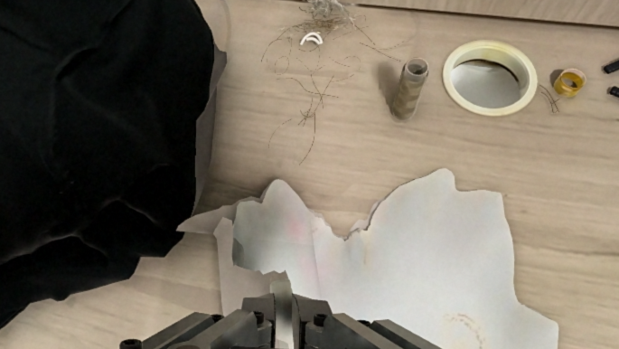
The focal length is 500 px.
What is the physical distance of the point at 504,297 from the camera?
349mm

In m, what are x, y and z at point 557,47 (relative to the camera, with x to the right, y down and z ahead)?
(0.201, -0.104, 0.435)

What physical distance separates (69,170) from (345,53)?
0.822ft

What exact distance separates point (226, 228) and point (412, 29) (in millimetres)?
256

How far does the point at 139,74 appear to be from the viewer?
33.9 cm

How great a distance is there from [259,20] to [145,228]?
0.738ft

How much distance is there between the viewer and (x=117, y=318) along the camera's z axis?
1.141 feet

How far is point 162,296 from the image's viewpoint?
0.354 m

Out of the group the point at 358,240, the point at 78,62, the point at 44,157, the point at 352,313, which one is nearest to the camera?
the point at 44,157

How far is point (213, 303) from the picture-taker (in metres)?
0.352

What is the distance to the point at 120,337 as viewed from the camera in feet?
1.123

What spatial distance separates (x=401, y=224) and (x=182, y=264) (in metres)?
0.164

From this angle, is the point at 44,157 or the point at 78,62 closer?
the point at 44,157

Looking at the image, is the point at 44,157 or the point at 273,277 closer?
the point at 273,277

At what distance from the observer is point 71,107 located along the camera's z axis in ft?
0.965

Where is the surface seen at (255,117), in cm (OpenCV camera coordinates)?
(-4.7, -4.8, 41.3)

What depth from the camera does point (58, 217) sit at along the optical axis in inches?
11.68

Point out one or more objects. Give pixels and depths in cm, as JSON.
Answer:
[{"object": "cream ring", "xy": [472, 49], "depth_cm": 43.6}, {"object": "khaki thread spool", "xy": [414, 71], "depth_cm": 37.3}]
